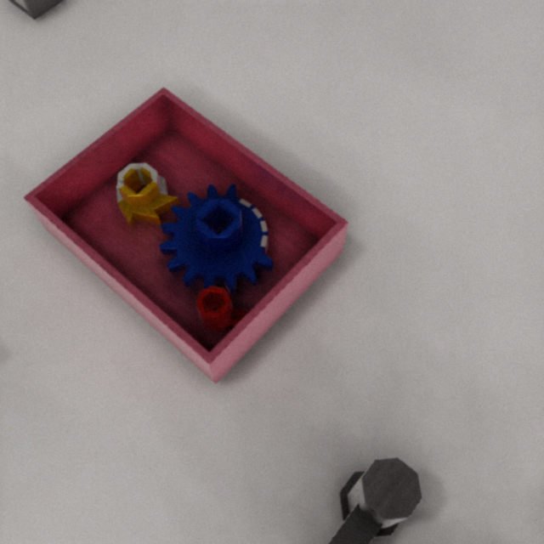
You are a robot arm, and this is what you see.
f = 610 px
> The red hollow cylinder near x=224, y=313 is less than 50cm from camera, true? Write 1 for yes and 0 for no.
1
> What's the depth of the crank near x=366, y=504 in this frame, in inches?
It's roughly 6.6in from the lens.
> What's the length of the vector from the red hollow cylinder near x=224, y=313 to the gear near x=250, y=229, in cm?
Best guess: 4.0cm.
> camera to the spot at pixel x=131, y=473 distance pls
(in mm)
About 214mm.
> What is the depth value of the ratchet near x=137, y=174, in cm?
25.2cm or so.
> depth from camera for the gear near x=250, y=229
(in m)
Depth: 0.243m.
